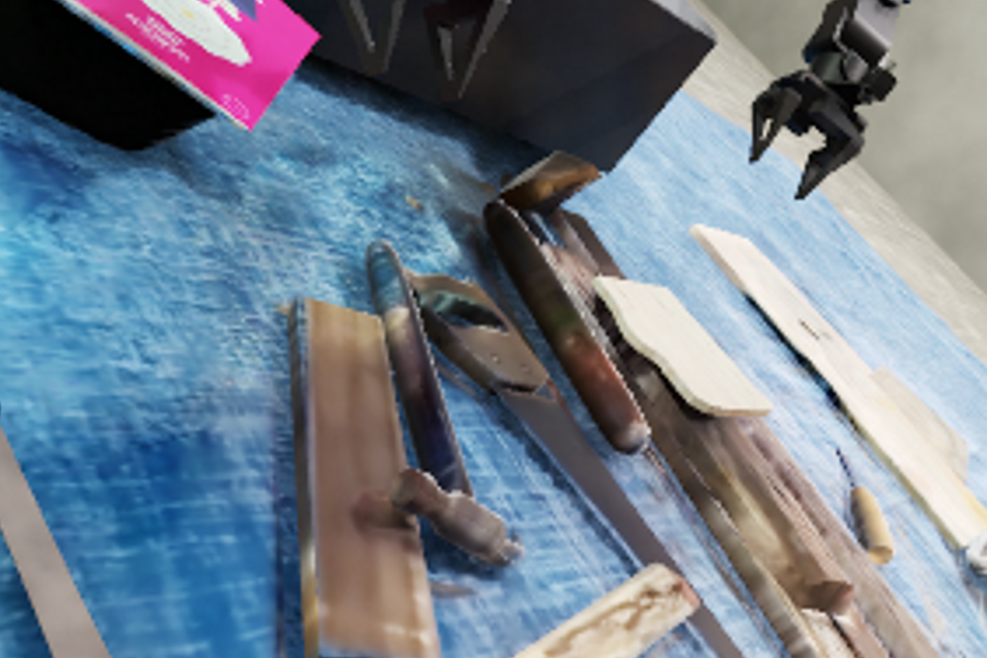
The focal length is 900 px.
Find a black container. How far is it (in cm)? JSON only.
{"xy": [106, 85], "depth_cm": 60.5}
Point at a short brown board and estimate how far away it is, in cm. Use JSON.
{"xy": [379, 621], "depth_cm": 47.4}
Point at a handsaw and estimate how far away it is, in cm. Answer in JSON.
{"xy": [502, 355], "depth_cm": 73.6}
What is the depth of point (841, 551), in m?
0.89
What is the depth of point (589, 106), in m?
1.10
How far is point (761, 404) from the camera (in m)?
0.88
